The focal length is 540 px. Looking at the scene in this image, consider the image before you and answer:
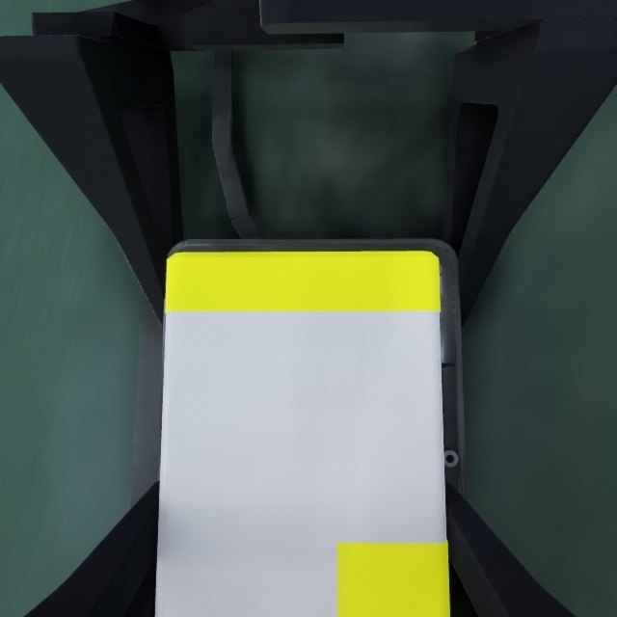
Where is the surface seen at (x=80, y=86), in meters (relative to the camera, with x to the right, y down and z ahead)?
(-0.045, -0.044, 0.107)

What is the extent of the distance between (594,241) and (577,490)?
0.246 feet

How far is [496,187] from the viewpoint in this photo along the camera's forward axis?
0.120m

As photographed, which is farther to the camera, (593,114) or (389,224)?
(389,224)

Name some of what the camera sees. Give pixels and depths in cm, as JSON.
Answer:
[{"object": "dark grey flat cable", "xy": [223, 157], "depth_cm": 15.9}]

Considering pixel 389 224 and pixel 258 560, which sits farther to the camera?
pixel 389 224

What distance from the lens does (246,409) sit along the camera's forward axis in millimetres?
106

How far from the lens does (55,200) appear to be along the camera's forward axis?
175mm

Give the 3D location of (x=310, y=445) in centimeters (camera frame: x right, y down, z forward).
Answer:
(0.0, 2.7, 10.5)

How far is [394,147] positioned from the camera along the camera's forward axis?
173 millimetres

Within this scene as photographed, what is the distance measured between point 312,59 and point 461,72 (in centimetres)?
5.1

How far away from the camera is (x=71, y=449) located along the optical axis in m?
0.165

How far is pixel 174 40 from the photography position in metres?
0.145

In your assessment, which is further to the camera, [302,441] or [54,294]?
[54,294]

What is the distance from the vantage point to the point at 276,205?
17.2 centimetres

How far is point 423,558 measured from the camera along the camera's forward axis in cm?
10.1

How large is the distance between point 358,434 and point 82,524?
0.104m

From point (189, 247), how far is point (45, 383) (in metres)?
0.066
